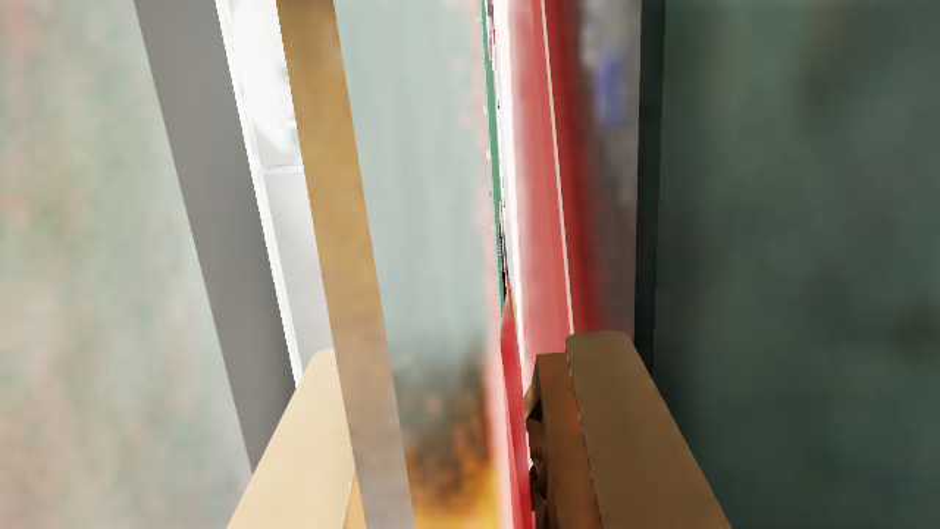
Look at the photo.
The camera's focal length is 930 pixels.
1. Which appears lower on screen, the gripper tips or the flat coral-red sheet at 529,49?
the gripper tips
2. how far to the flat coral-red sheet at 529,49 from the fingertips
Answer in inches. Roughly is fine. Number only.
3
